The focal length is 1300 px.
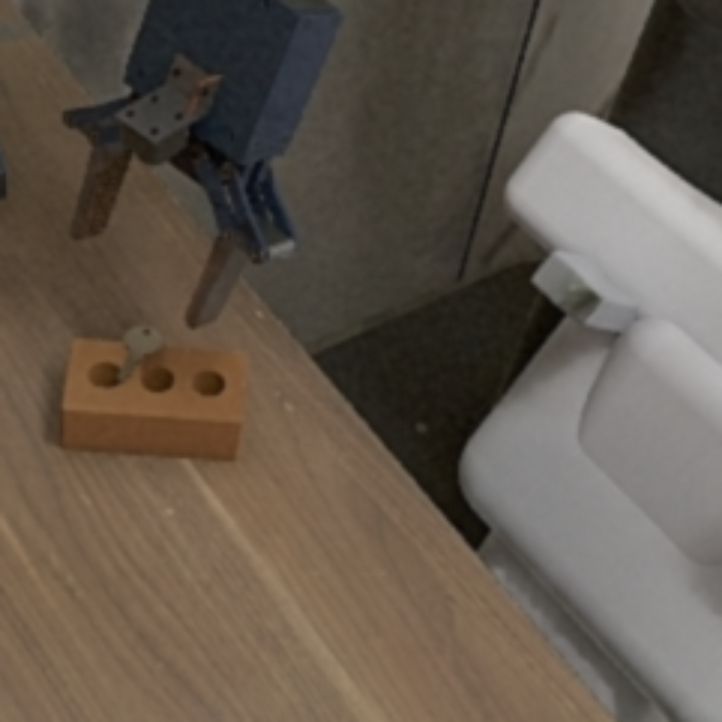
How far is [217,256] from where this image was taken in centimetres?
66.4

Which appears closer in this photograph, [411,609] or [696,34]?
[411,609]

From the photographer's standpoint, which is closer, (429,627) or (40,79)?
(429,627)

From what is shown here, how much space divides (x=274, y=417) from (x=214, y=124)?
0.730 feet

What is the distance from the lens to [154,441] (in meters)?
0.751

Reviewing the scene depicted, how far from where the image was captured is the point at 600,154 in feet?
3.272

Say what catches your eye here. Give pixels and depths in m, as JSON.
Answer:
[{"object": "brown block", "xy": [178, 393], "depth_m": 0.746}]

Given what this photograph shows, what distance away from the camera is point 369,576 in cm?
73.5

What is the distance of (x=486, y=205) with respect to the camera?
2.055 metres

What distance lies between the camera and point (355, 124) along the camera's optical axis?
1.711 m

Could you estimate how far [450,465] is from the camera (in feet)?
4.621

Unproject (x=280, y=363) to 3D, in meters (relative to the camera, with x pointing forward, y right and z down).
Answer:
(0.826, -0.051, 0.001)

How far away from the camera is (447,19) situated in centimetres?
167.5

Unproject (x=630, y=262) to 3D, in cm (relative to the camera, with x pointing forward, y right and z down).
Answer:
(97.9, 20.6, -7.5)

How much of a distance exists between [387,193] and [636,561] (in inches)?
38.63

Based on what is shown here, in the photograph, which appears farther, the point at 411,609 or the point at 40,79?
the point at 40,79

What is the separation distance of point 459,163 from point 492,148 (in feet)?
0.213

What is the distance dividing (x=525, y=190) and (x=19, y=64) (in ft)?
1.308
